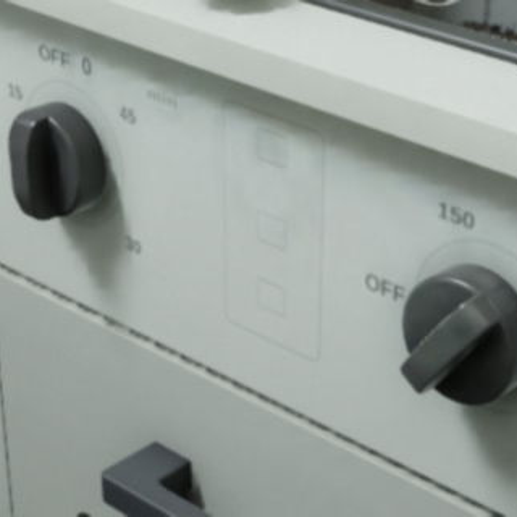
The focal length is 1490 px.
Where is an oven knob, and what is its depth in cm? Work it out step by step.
Position in the image: (454, 338)
Edge pixels: (467, 405), (471, 263)
Apparent size = sqrt((471 - 467)**2 + (405 - 263)**2) = 142 px
Physical size ~ 4.0 cm
Distance = focal length * physical size / apparent size = 1490 * 4.0 / 142 = 42.0 cm
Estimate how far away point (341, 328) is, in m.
0.461
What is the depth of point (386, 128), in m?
0.405
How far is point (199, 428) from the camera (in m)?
0.523
